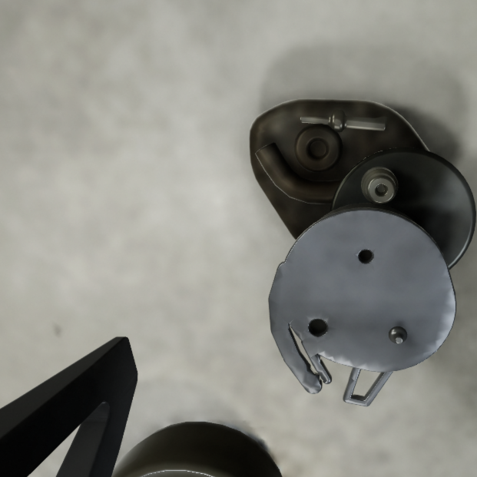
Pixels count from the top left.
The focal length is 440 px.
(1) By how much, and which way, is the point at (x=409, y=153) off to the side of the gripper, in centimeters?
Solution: right: 2.5 cm
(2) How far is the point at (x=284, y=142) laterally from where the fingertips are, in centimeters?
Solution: left: 1.4 cm
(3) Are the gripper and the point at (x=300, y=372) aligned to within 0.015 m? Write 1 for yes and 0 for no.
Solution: 0
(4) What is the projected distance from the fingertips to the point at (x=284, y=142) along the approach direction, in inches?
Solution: 2.4 in
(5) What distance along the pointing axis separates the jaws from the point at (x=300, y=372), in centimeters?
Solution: 1.7 cm
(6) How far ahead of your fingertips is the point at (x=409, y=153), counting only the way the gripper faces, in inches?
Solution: 1.9 in
